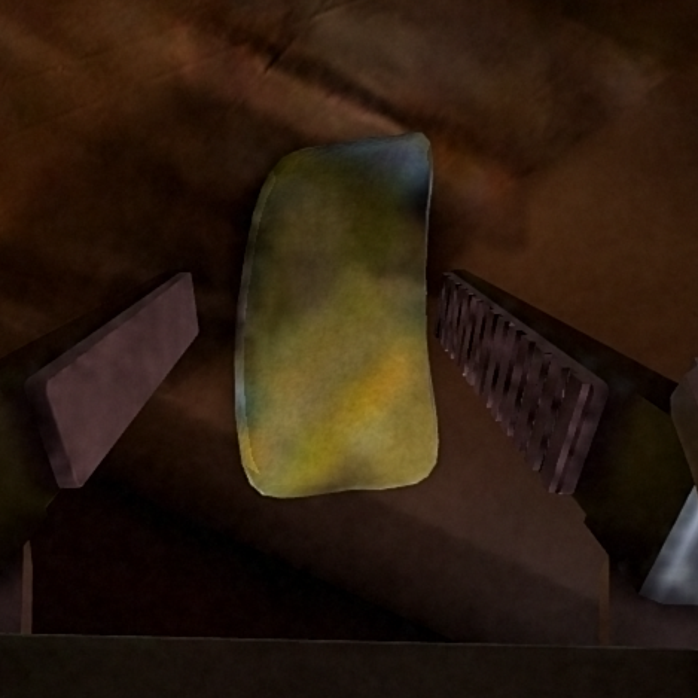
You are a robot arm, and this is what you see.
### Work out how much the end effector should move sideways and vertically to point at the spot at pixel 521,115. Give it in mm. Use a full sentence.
The planar move that aligns the end effector with the spot at pixel 521,115 is 70 mm to the right and 55 mm up.

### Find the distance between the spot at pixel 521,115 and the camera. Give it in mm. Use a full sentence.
In this image, the depth of the spot at pixel 521,115 is roughly 117 mm.

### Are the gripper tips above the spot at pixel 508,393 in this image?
Yes.

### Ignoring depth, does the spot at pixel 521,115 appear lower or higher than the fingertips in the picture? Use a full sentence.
The spot at pixel 521,115 is higher in the picture.

